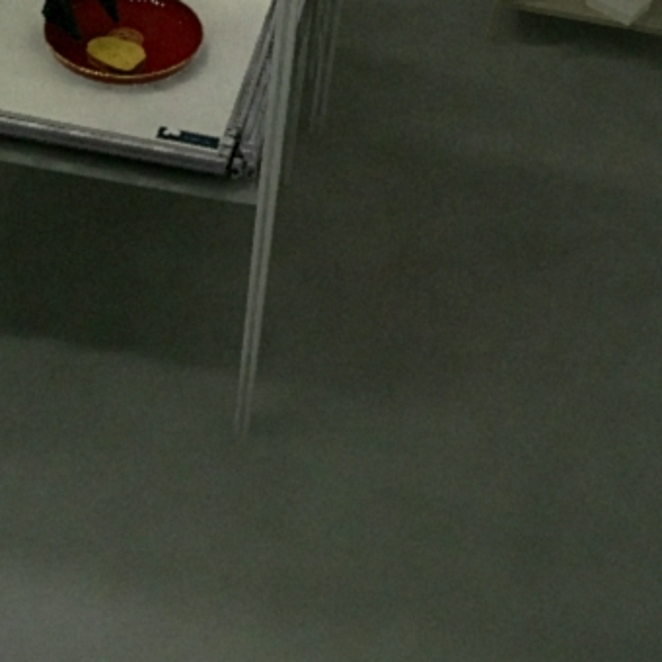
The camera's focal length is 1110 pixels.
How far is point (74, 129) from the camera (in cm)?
196.8
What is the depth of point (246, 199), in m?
1.99
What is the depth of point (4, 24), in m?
2.14
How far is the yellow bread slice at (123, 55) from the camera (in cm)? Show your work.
True span ≈ 10.6 cm
Opposite edges: (87, 55), (145, 55)
Span in pixels = 145 - 87 = 58 px
Distance from the camera = focal length · true span / span in pixels = 1110 · 10.6 / 58 = 202.9 cm
